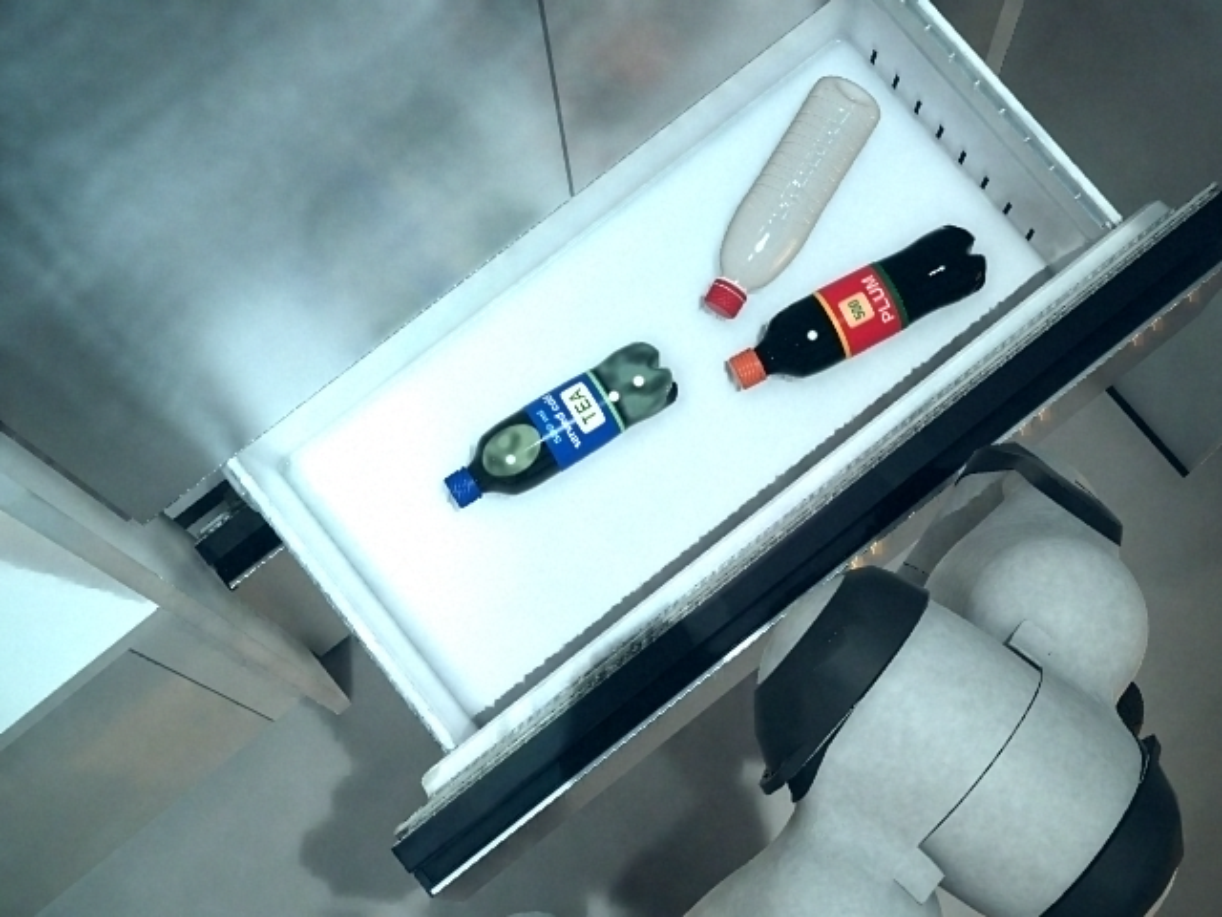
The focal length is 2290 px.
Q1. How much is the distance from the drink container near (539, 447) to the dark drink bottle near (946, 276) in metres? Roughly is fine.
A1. 0.4 metres

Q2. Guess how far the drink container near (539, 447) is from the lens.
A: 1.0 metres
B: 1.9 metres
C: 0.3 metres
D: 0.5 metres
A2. B

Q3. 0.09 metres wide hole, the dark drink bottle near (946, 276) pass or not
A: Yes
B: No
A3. A

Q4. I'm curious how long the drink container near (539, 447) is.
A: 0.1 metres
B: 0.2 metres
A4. B

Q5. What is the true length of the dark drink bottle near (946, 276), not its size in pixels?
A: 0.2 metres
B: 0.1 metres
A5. A

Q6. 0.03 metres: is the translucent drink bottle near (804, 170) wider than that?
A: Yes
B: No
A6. A

